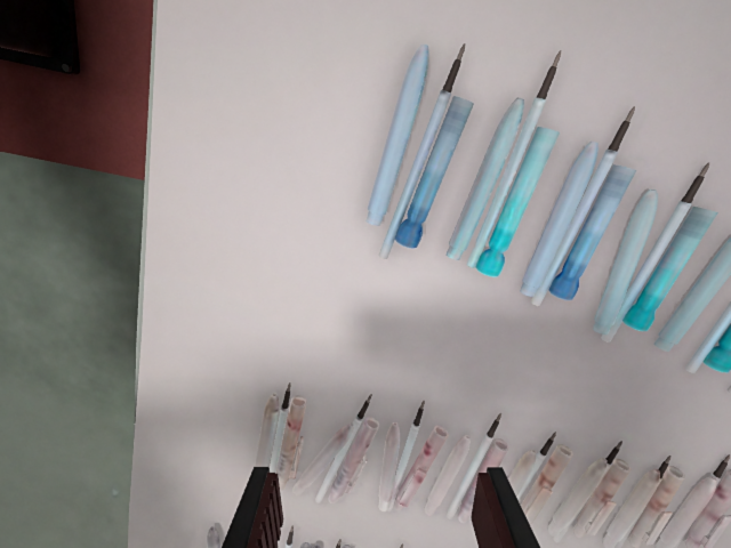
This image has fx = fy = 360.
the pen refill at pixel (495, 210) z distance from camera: 19.3 cm
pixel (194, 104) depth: 17.9 cm
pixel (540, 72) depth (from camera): 17.2 cm
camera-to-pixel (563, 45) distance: 16.8 cm
